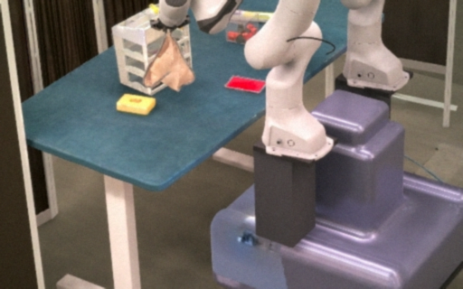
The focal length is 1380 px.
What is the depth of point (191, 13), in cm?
509.1
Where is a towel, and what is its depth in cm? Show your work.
Position in the image: (164, 65)
Edges: (143, 78), (183, 56)
Size in pixels = √((183 − 143)² + (78 − 56)²) = 46 px
Physical size ≈ 14.9 cm
Distance from the camera = focal length × physical size ÷ size in pixels = 1380 × 14.9 ÷ 46 = 447.0 cm
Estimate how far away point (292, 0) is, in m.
3.90
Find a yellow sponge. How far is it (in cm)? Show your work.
Position in the image: (129, 106)
Edges: (117, 101), (154, 108)
Size in pixels = √((154 − 117)² + (108 − 101)²) = 38 px
Physical size ≈ 12.1 cm
Distance from the camera = focal length × physical size ÷ size in pixels = 1380 × 12.1 ÷ 38 = 439.4 cm
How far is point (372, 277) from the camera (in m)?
4.28
